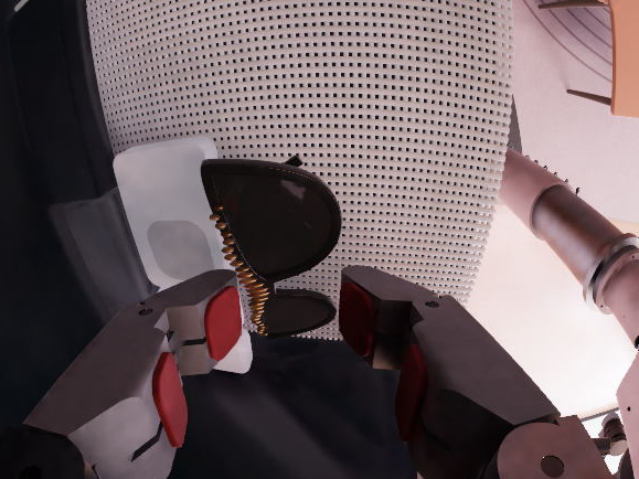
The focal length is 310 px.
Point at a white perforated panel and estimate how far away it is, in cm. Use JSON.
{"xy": [157, 45], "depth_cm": 12.5}
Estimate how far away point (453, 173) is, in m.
0.14
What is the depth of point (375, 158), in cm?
14.6
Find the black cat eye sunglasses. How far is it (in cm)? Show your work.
Pixel: (301, 216)
Opposite edges: (224, 252), (341, 227)
Span in the image = √((341 − 224)² + (252 − 227)²) = 120 px
Real span ≈ 5.0 cm
Distance from the camera = focal length × real span / span in the image = 310 × 5.0 / 120 = 12.9 cm
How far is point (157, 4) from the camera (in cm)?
11.1
